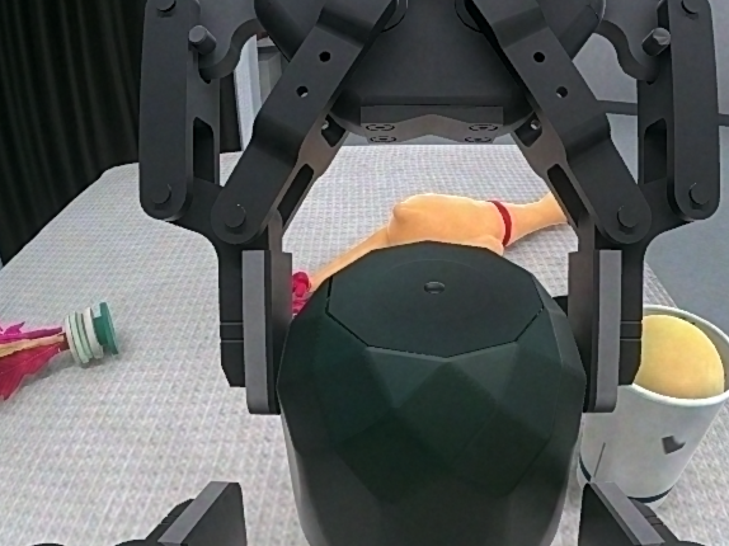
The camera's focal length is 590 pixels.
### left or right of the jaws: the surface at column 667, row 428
right

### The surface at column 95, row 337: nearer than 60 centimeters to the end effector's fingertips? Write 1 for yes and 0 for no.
1

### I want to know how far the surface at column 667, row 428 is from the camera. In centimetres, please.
23.1

